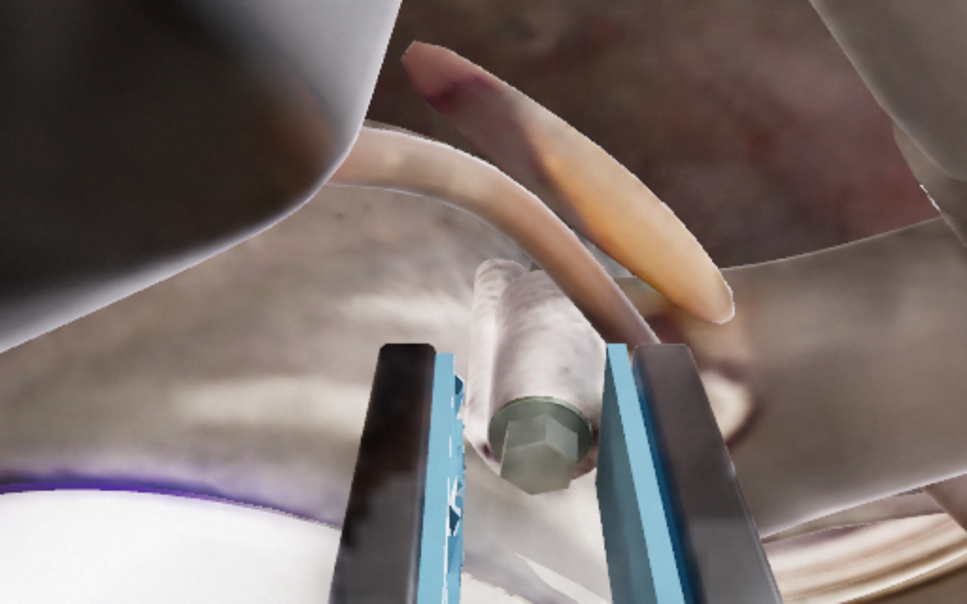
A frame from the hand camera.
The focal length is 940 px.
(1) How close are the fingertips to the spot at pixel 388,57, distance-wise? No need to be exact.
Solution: around 9 cm
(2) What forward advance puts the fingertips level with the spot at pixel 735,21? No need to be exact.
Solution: around 8 cm
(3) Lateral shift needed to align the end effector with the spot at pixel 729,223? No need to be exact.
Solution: 4 cm right
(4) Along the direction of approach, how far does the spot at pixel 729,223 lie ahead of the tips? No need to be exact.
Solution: around 8 cm
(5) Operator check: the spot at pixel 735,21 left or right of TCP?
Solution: right
